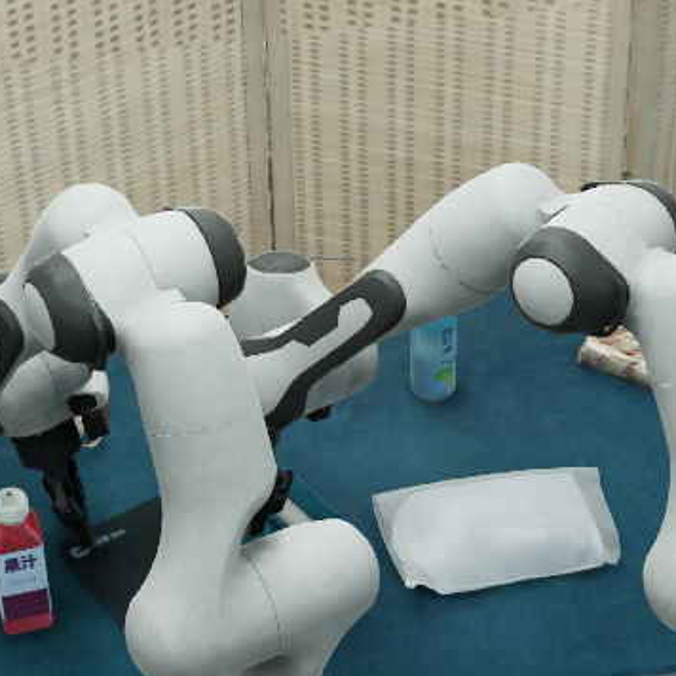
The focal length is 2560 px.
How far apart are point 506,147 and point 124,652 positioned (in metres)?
0.892

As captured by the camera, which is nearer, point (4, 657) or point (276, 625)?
point (276, 625)

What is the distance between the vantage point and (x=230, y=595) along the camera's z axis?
93.69 inches

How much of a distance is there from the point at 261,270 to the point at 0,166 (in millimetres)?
593

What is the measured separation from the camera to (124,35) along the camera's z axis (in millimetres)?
3215

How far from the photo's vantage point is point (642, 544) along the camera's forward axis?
299.5 centimetres

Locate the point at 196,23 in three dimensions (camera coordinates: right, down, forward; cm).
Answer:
(-18.1, -40.1, 328.3)

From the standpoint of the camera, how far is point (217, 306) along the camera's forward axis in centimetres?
245.2

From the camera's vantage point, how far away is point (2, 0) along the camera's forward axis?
3.073 metres

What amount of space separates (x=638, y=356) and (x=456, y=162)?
38.9cm

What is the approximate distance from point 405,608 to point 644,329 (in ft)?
2.074

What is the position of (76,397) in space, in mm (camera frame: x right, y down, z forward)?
(-293, 67, 2874)

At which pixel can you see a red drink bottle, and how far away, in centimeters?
(14, 587), 285.3 centimeters

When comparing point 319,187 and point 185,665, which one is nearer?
point 185,665

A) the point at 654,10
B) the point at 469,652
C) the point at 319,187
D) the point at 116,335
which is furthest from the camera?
the point at 319,187

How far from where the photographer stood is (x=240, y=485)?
2.366 metres

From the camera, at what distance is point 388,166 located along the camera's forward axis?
3.428 m

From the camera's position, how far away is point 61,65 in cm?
317.9

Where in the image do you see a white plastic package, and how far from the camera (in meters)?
(464, 542), 2.937 meters
